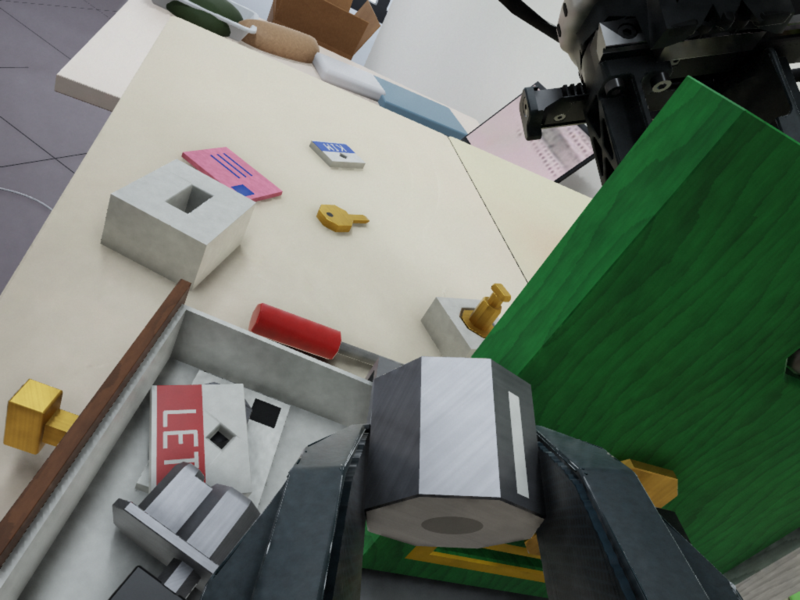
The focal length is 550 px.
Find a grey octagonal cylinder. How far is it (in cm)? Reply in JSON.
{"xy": [483, 426], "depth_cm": 8.5}
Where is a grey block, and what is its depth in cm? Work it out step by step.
Location: (162, 227)
Edges: (117, 190), (232, 250)
Span in the image = √((232 - 117)² + (250 - 190)²) = 130 px
Physical span ≈ 7.4 cm
Distance from the camera = focal length · physical span / span in the image = 550 · 7.4 / 130 = 31.3 cm
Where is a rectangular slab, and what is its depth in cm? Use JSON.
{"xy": [333, 151], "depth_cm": 54.0}
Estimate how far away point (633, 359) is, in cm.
12.6
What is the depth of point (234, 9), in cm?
115.1
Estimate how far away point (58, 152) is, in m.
1.59
